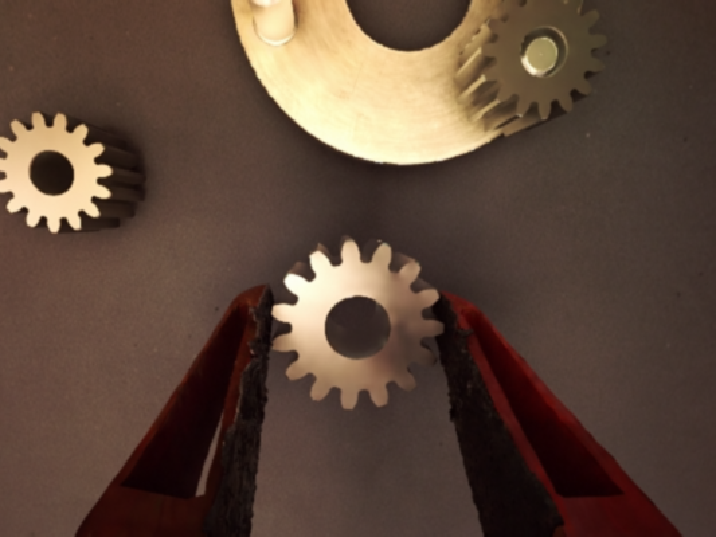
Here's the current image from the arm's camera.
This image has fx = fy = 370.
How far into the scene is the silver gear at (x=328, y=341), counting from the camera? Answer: 88 mm
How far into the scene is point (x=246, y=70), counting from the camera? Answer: 148 mm
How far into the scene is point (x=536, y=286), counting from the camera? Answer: 171 mm
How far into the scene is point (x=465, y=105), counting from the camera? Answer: 150 mm
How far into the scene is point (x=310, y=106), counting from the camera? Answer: 144 mm
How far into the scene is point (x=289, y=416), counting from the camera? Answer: 169 mm
